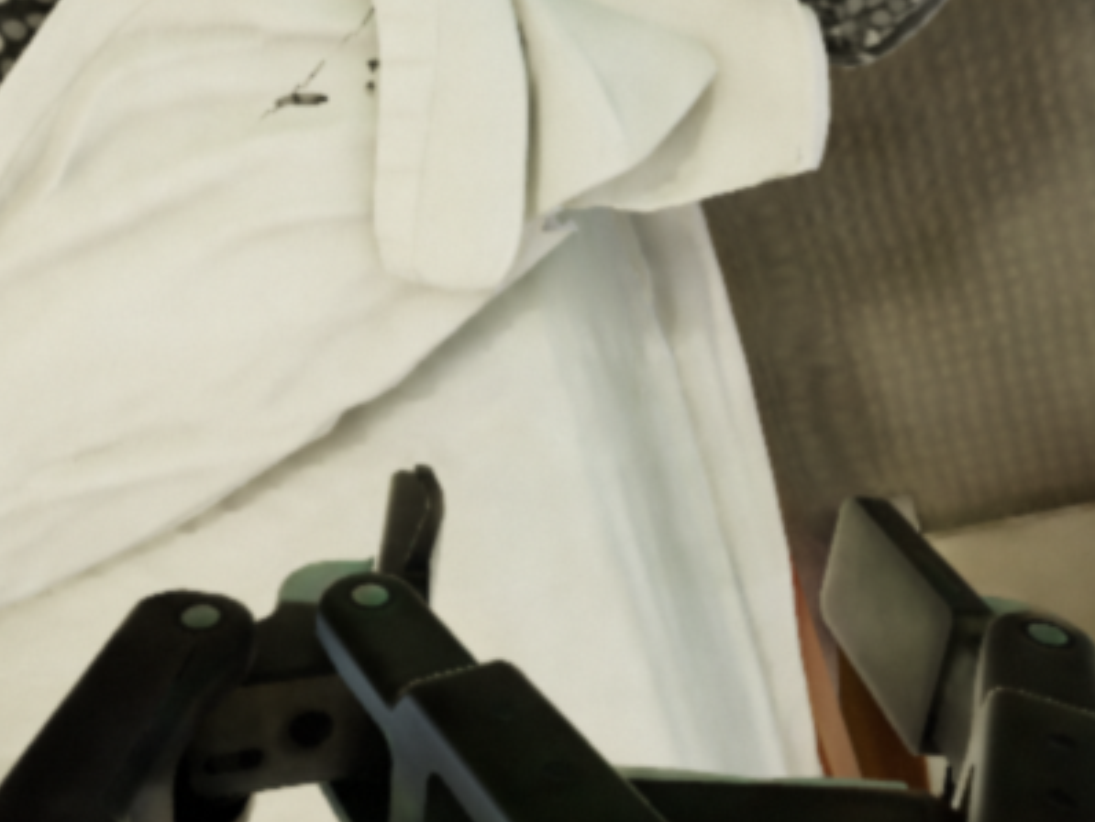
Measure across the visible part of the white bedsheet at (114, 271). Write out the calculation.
Actual span ≈ 17.7 cm
Opposite edges: (5, 77), (236, 488)
Apparent span = √((236 - 5)² + (488 - 77)²) = 471 px
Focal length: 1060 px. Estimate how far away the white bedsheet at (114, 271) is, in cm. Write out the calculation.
Distance = focal length · actual span / apparent span = 1060 · 17.7 / 471 = 39.8 cm
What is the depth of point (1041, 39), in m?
0.93
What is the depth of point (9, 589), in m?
0.52
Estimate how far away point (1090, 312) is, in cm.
101.2
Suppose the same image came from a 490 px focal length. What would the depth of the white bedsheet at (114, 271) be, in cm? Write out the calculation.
Distance = focal length · actual span / apparent span = 490 · 17.7 / 471 = 18.4 cm
